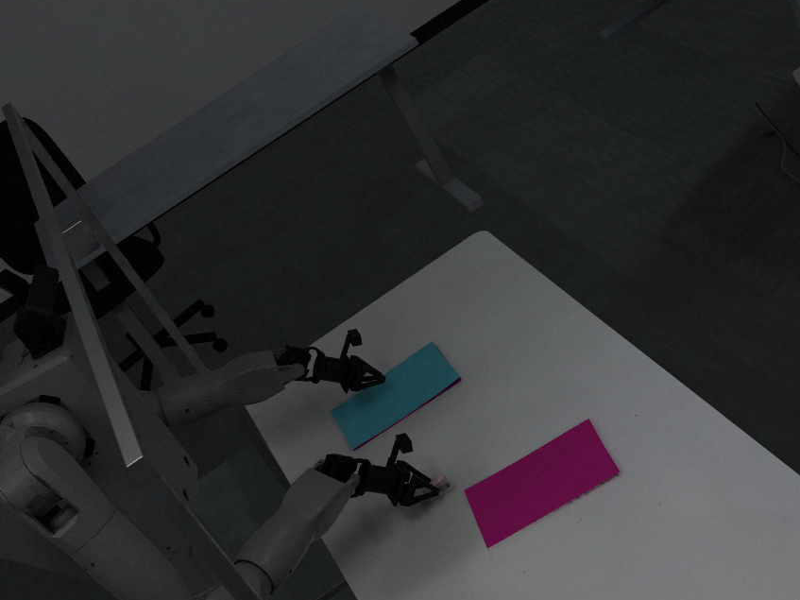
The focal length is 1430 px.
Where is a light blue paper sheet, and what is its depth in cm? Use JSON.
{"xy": [353, 417], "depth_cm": 344.2}
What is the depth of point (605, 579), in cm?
261.0
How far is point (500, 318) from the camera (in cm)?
347.6
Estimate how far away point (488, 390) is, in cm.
326.1
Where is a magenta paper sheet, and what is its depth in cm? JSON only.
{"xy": [505, 490], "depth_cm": 294.8}
